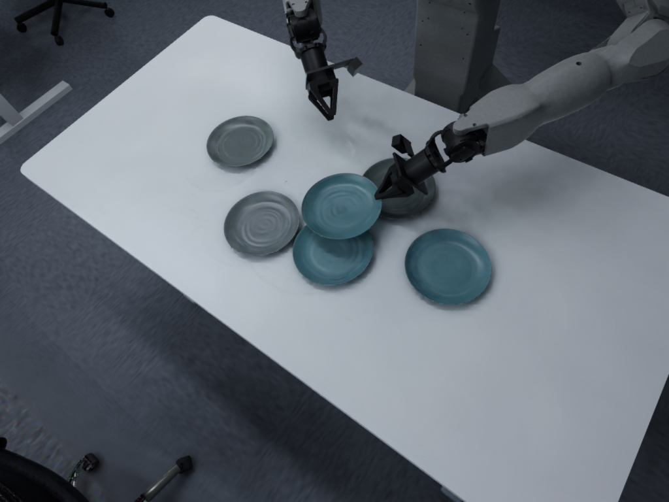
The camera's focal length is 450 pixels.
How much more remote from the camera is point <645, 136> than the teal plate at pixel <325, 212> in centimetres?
100.2 centimeters

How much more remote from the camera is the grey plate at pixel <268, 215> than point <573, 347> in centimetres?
22.5 centimeters

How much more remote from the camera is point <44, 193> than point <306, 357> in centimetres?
132.4 centimeters

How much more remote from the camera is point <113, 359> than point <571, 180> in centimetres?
70.6 centimeters

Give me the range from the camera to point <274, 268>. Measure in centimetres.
103.3 centimeters

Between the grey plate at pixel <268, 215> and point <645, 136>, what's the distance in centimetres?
187.7 centimeters

